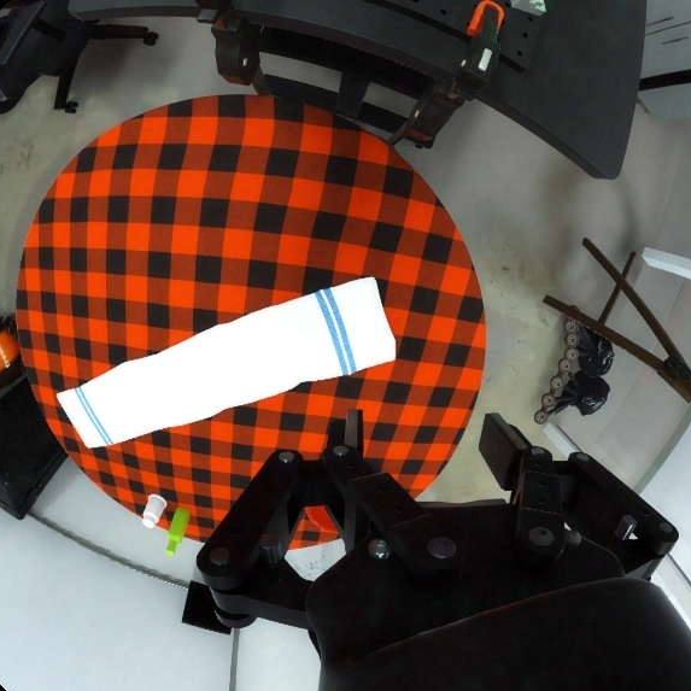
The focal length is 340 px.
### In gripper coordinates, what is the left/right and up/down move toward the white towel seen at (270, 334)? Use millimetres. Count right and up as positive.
(-169, -19)

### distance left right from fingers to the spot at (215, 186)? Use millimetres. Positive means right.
-235

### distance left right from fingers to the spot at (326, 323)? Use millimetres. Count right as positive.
-87

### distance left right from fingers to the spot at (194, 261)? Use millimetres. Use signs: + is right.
-274

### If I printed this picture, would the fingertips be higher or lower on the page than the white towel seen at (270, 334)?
lower

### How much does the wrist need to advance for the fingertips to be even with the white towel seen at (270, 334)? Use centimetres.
32

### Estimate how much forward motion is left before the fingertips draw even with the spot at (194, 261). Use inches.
12

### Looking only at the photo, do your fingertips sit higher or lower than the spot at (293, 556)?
higher

